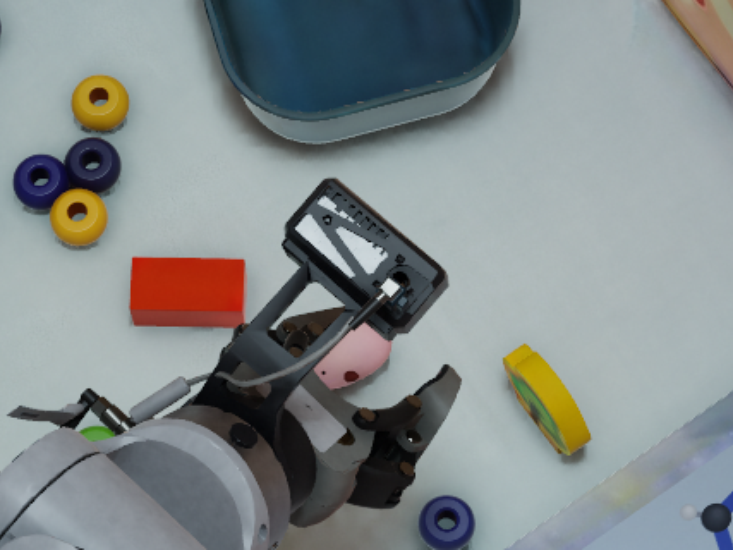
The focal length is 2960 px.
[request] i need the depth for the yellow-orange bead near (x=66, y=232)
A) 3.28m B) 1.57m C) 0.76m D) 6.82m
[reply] B) 1.57m
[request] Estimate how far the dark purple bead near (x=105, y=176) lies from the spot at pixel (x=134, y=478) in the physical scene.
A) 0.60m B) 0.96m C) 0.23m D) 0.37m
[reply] D) 0.37m
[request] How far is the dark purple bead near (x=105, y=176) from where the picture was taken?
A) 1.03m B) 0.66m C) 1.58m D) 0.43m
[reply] C) 1.58m
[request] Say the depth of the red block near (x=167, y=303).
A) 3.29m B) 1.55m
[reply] B) 1.55m
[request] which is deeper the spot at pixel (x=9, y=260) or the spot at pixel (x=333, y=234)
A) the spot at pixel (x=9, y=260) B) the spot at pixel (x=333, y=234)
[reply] A) the spot at pixel (x=9, y=260)
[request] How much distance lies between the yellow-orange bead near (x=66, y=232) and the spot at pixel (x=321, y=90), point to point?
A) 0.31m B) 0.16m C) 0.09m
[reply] B) 0.16m
